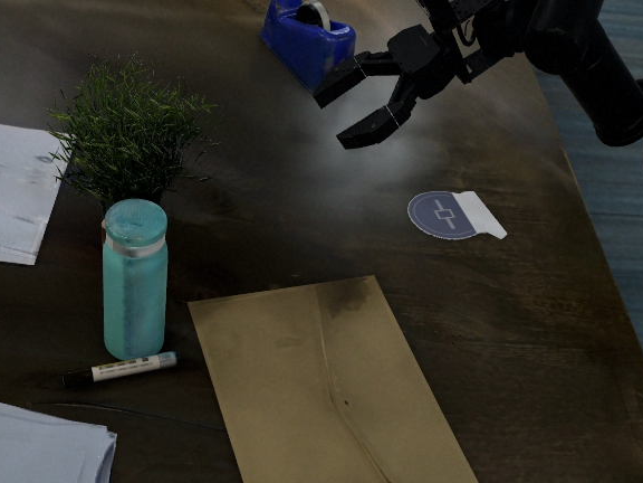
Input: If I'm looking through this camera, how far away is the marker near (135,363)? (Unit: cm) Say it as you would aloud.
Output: one hundred seven centimetres
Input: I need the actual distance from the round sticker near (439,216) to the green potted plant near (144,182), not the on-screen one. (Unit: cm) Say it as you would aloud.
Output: forty-four centimetres
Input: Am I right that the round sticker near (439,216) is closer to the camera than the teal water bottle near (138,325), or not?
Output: no
